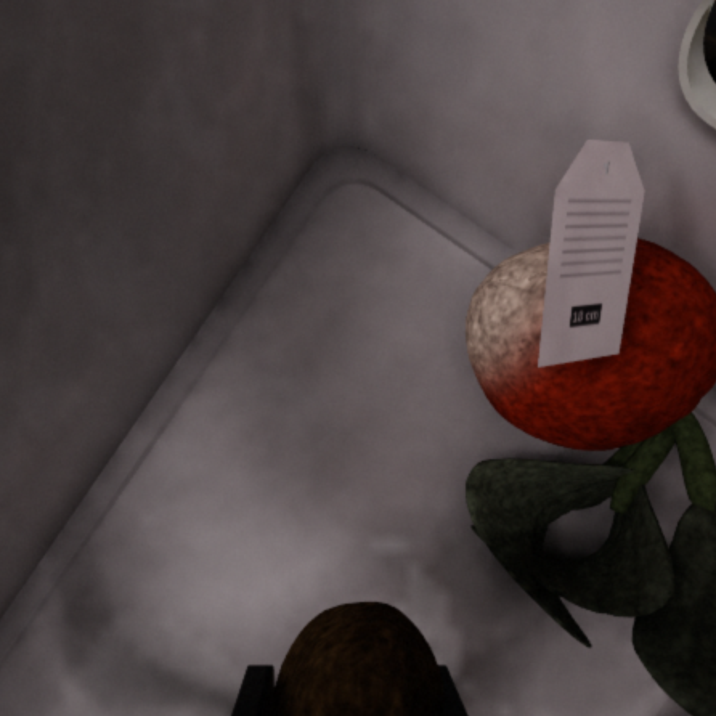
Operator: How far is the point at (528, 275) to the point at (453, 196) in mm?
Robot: 67
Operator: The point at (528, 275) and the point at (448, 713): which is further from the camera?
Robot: point at (528, 275)
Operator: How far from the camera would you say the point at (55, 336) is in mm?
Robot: 108
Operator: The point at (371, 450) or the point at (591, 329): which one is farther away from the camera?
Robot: point at (371, 450)
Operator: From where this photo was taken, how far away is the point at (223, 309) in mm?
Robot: 185
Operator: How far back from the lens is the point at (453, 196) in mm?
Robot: 190
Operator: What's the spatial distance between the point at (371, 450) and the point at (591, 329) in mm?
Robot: 99
